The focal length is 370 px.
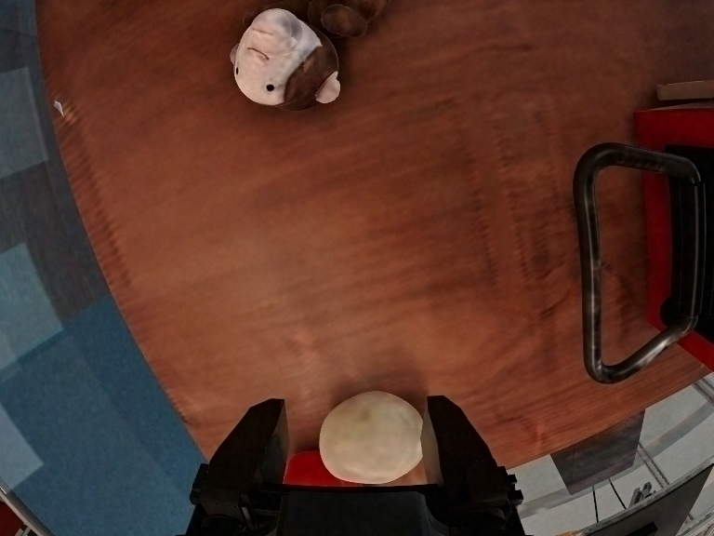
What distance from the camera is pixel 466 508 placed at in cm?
7.5

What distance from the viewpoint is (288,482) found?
167 millimetres

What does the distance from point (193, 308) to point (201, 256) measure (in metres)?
0.028

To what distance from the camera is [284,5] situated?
0.372ft

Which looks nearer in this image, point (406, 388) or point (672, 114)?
point (672, 114)

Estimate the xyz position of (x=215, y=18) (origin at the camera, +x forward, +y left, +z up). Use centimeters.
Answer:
(12.4, 6.1, 10.7)

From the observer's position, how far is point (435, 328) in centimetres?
16.6

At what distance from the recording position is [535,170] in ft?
0.466

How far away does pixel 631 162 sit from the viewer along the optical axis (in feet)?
0.327

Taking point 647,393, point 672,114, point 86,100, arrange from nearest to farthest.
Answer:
point 672,114 < point 86,100 < point 647,393

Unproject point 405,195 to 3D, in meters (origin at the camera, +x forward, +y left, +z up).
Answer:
(0.148, -0.020, 0.030)

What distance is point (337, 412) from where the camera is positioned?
157 mm

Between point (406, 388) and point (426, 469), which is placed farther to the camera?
point (406, 388)

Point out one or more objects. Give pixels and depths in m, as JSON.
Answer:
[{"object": "wooden drawer box", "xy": [691, 90], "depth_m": 0.097}, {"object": "red drawer", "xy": [682, 304], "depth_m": 0.116}, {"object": "brown plush monkey", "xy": [270, 43], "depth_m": 0.093}]

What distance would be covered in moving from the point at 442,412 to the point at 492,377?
0.069m

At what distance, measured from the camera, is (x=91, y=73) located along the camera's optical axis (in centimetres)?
12.9

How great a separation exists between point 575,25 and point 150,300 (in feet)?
0.800
